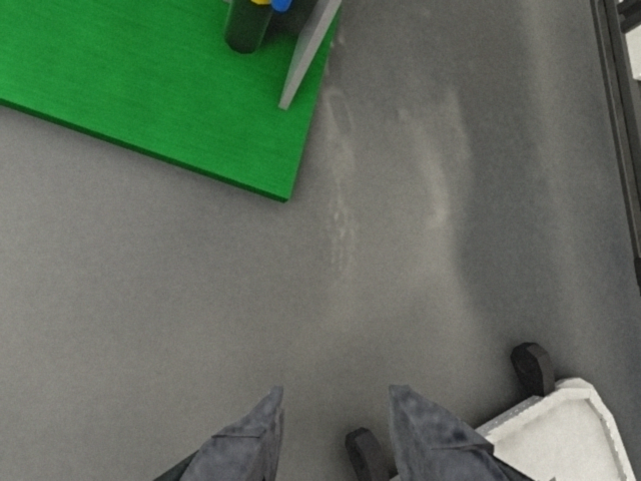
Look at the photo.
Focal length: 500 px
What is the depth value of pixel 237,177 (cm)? 21.4 cm
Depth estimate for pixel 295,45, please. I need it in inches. 9.3 in
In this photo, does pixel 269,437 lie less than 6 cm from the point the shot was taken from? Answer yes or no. No
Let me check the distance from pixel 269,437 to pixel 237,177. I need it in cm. 13.2 cm
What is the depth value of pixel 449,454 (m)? 0.089 m
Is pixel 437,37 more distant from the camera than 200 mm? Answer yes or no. Yes
